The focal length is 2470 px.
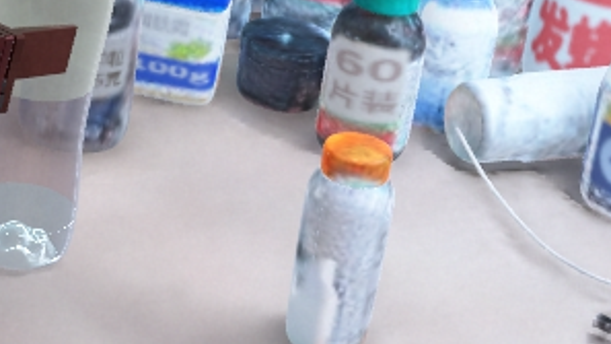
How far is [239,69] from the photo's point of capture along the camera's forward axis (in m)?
1.48

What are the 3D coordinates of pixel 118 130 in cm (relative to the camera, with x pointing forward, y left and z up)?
(138.7, 10.5, 2.3)

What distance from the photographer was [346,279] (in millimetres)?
1194

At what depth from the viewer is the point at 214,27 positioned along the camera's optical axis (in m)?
1.44

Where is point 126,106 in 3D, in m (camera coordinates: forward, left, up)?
(1.386, 0.101, 0.037)

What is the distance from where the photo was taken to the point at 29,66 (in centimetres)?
113.9

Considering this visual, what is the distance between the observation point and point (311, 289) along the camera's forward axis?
1.20 metres

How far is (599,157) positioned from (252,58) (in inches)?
8.48

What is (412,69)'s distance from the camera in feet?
4.60

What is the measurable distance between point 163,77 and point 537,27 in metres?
0.25

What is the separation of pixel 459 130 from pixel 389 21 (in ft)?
0.26

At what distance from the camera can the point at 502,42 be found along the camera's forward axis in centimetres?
154.9

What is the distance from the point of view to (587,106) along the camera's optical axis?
1.44 m

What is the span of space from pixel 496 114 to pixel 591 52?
139 millimetres

